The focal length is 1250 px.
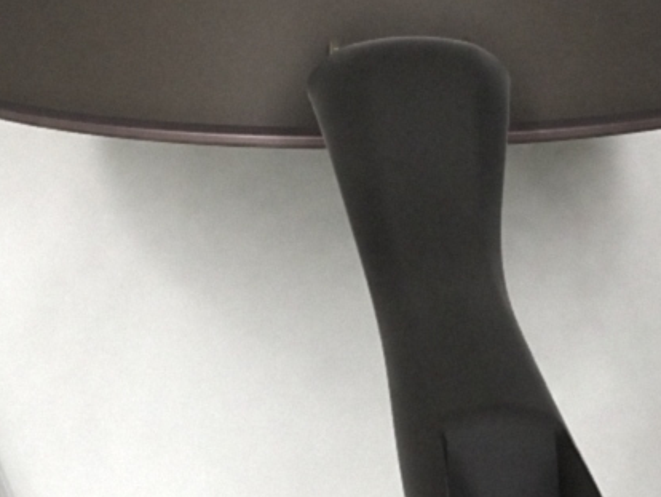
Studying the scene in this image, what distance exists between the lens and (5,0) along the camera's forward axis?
35.2 centimetres

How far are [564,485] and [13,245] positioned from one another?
1.508 ft

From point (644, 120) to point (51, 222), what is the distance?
344 millimetres

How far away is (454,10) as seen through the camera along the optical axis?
0.314 metres

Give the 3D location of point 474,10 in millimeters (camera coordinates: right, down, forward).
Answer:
(35, -58, 315)

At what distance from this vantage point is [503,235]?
23.56 inches

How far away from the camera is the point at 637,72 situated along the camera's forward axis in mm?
328

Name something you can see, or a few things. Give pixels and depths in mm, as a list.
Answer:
- frying pan [452, 10]: 314 mm

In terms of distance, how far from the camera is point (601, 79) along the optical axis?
32.3 centimetres

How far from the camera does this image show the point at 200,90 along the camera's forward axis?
318mm

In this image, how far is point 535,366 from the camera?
200 mm

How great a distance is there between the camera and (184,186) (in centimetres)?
59.7

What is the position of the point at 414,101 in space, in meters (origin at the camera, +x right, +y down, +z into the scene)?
(0.017, -0.030, 0.264)
